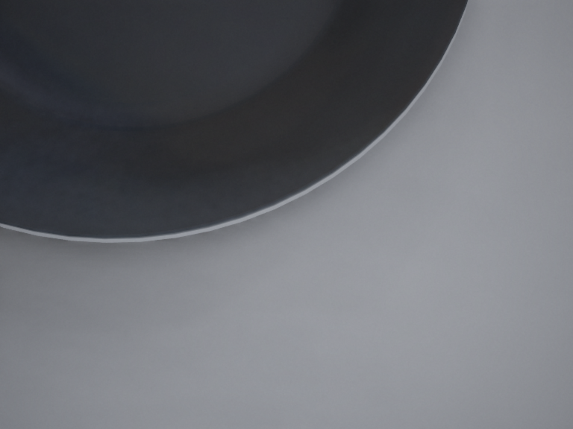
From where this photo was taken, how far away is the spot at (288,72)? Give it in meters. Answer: About 0.204 m.
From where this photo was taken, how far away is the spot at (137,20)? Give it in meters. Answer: About 0.208 m.
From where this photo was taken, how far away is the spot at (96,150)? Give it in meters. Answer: About 0.192 m.
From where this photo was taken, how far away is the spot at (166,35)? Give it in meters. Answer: About 0.207 m.
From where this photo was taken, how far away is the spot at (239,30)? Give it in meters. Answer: About 0.208 m.
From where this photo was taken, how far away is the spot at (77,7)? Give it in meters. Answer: About 0.209 m.
